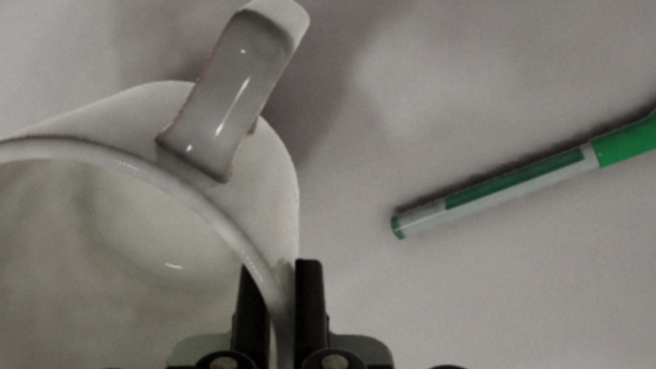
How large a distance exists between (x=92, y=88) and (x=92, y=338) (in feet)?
0.32

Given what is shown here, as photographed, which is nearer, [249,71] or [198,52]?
[249,71]

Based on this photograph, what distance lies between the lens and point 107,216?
229mm

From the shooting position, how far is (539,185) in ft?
0.80

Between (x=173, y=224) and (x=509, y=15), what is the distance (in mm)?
132

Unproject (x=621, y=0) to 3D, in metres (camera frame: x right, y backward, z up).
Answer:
(0.095, -0.229, 0.059)

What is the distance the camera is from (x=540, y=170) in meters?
0.24

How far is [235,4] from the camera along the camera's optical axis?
0.24 meters

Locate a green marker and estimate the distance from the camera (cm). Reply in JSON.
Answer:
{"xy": [563, 162], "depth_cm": 24.1}

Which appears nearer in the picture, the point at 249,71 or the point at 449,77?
the point at 249,71

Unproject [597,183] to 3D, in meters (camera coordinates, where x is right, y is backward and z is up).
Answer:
(0.098, -0.254, 0.000)

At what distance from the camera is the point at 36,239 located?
200 millimetres

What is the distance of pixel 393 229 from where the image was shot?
0.841ft

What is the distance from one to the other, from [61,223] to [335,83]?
0.342 ft

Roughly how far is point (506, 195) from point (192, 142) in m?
0.14

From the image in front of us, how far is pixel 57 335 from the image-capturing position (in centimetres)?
19.5

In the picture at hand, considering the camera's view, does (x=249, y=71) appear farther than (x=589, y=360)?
No

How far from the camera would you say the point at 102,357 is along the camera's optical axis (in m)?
0.20
